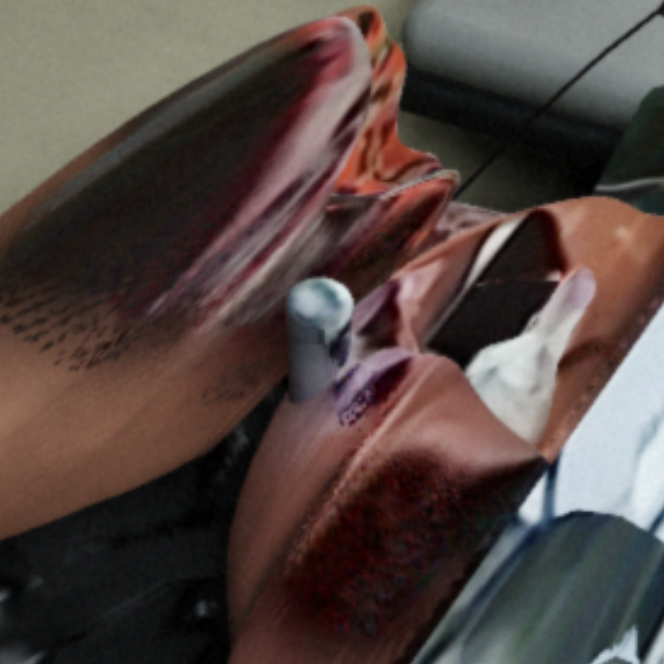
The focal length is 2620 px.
**Question:** The spot at (558, 59) from the pale grey cylinder near (328, 306), distance?
1) 5.3 feet
2) 3.1 feet
**Answer:** 2

**Question:** The spot at (226, 318) from the spot at (442, 611), distance?
1) 0.5 feet
2) 0.2 feet
3) 2.4 feet
4) 1.1 feet
**Answer:** 4

**Question:** The spot at (393, 556) from the spot at (650, 614), distance?
1) 1.0 feet
2) 0.1 feet
3) 0.2 feet
4) 0.5 feet
**Answer:** 1

**Question:** The spot at (25, 534) from the spot at (236, 90), distance?
1) 0.4 feet
2) 0.8 feet
3) 1.5 feet
**Answer:** 3

**Question:** Please tell me the depth of the pale grey cylinder near (328, 306) as seen from the camera.
1) 3.7 feet
2) 7.4 feet
3) 14.6 feet
**Answer:** 2

**Question:** Which lies at a shorter distance from the camera: the spot at (558, 59) or the spot at (236, 90)?
1) the spot at (236, 90)
2) the spot at (558, 59)
**Answer:** 1

**Question:** Which lies at a shorter distance from the camera: the spot at (650, 614) or the spot at (226, 318)?
1) the spot at (226, 318)
2) the spot at (650, 614)
**Answer:** 2

